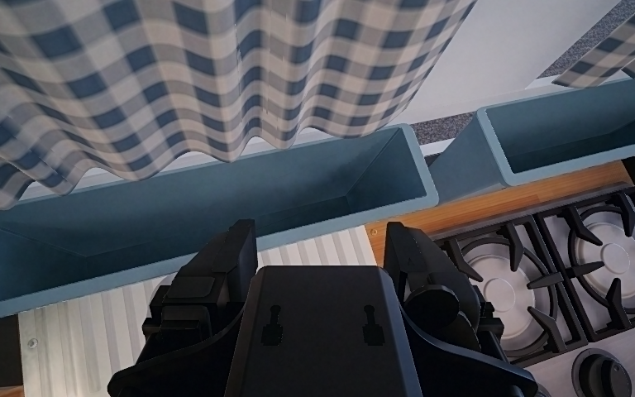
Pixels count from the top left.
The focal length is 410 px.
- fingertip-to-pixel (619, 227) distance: 0.44 m
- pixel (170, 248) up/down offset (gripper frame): 0.10 m down
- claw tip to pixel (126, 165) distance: 0.08 m
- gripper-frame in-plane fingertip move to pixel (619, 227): 0.33 m right / 0.14 m down
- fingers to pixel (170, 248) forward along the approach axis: 0.15 m
